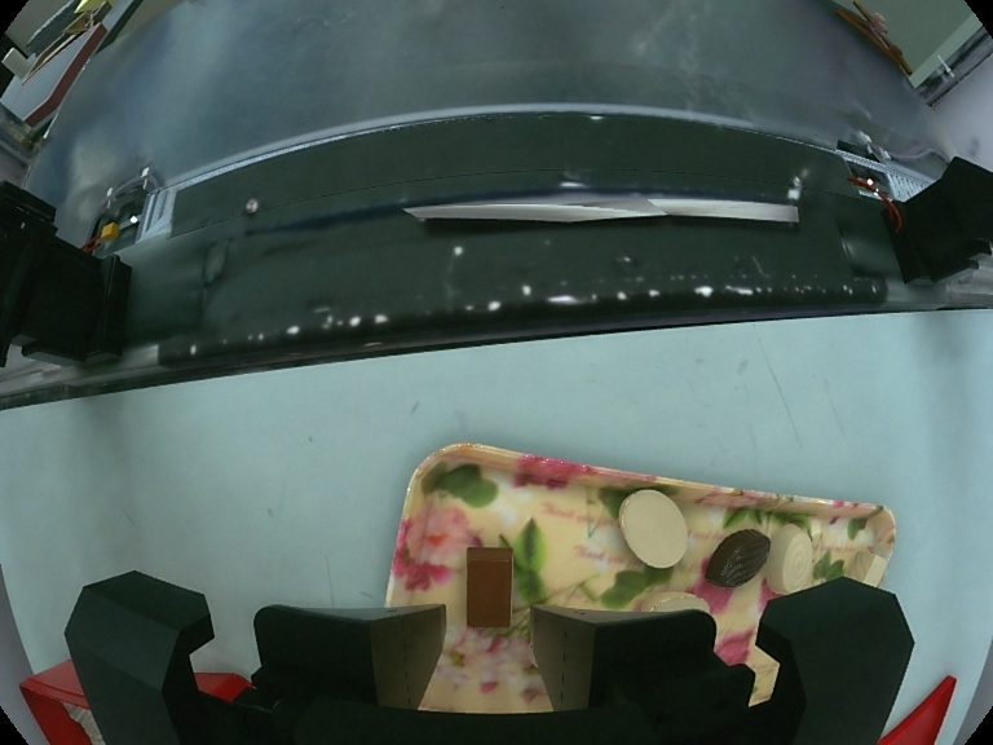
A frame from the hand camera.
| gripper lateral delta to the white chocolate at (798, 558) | 6.3 in right. |
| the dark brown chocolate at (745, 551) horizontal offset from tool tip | 4.8 in right. |
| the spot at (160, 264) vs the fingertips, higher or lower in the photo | Higher. |
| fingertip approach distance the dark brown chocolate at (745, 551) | 1.0 in. |
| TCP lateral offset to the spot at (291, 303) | 4.0 in left. |
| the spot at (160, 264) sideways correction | 8.3 in left. |
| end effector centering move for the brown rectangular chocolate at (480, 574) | 0.1 in left, 0.3 in up. |
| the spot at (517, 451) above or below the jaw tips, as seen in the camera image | Above. |
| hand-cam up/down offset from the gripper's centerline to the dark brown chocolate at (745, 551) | 0.3 in up. |
